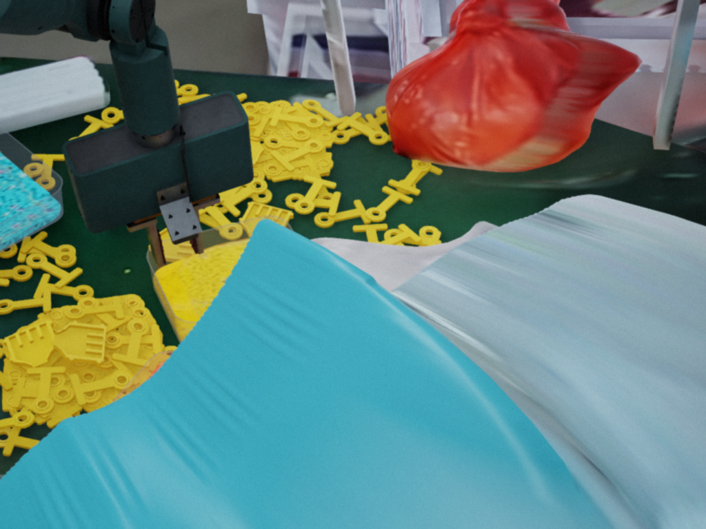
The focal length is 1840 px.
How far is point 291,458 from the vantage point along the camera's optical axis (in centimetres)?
101.4

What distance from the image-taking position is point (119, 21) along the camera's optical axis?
1418 mm

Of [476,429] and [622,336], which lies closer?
[476,429]

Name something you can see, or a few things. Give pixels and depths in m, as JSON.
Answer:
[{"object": "white power bank", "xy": [33, 87], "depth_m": 1.919}, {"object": "red plastic bag", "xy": [488, 80], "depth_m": 1.839}, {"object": "yellow t-shaped link", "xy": [320, 215], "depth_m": 1.823}]

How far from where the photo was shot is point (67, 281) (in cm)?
174.0

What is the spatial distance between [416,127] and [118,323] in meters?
0.37

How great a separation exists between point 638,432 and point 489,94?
772 millimetres

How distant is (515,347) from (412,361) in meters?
0.18

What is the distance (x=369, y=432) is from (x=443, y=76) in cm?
90.4

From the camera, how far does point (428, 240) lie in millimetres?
1800

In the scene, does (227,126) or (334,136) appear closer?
(227,126)

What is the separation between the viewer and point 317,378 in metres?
1.01

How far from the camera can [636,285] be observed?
121.8 centimetres

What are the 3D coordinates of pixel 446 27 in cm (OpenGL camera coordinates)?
(10.3, 26.2, -202.7)

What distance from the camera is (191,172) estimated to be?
1.56 meters

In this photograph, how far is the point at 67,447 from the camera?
41.61 inches

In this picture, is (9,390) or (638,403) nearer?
(638,403)

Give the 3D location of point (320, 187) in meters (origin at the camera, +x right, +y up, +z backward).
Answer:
(-0.032, 0.077, -1.847)
